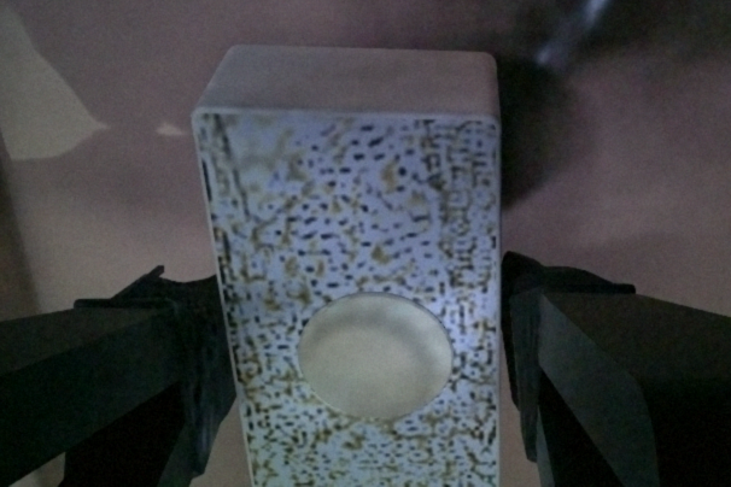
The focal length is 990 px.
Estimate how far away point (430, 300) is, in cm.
12.6
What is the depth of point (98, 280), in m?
0.172
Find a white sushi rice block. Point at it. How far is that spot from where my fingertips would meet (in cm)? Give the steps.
Where the fingertips would meet: pixel (376, 280), depth ~ 14.9 cm
White sushi rice block: pixel (392, 263), depth ~ 12.3 cm
Ahead = object depth - fingertip depth = 12.3 - 14.9 = -2.6 cm
Right of the fingertips ~ 0.4 cm
Down from the fingertips ~ -0.4 cm
Distance = sqrt(ahead**2 + right**2 + down**2) = sqrt((-2.6)**2 + 0.4**2 + (-0.4)**2) = 2.7 cm
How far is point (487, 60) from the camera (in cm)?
12.9
